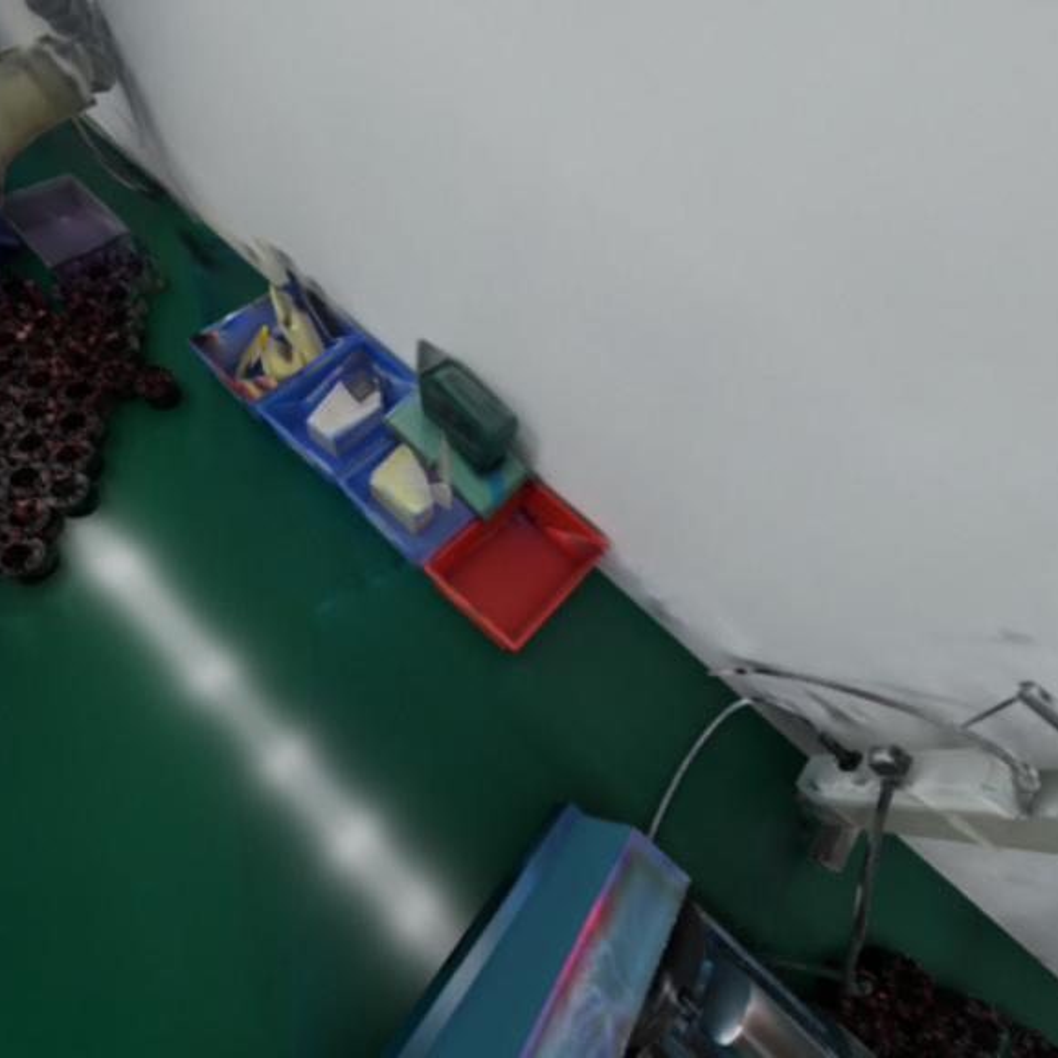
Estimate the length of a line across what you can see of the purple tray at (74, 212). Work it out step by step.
Physical span ≈ 12.4 cm
Edge pixels: (36, 253), (97, 198)
Apparent span = √((97 - 36)² + (253 - 198)²) = 82 px
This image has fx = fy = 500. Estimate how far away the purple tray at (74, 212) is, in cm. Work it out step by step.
Distance = focal length · physical span / apparent span = 500 · 12.4 / 82 = 75.6 cm
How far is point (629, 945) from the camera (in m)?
0.321
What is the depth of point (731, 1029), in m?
0.295
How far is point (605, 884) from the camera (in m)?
0.336
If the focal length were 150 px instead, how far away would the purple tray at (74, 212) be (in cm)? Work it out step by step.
Distance = focal length · physical span / apparent span = 150 · 12.4 / 82 = 22.7 cm
